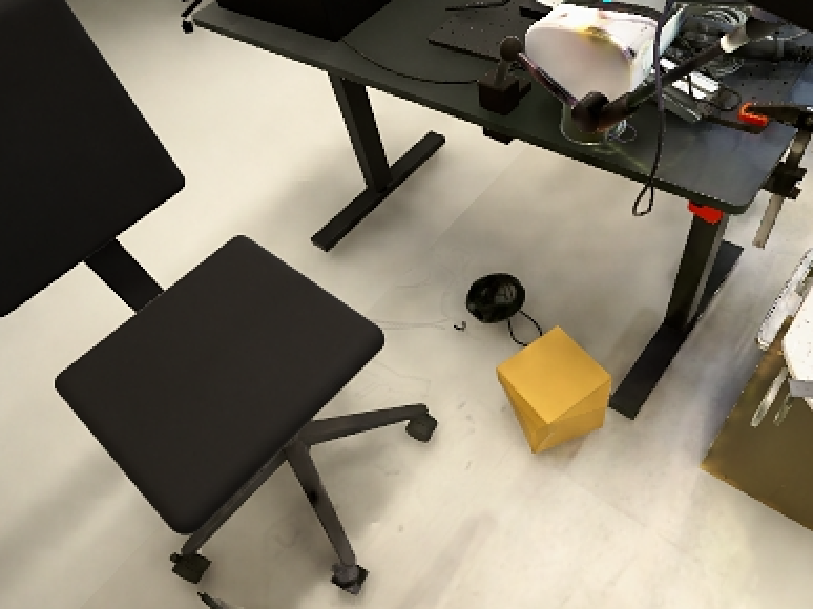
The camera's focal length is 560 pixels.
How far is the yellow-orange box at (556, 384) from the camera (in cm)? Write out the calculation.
True size: about 23.8 cm
Edge pixels: (536, 340), (580, 434)
Size in the image = sqrt((580 - 536)^2 + (434 - 340)^2) = 104 px
Distance = focal length * true size / size in the image = 560 * 23.8 / 104 = 128.2 cm
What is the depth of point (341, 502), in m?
1.302
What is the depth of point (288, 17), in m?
1.108
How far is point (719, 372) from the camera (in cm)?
135.7
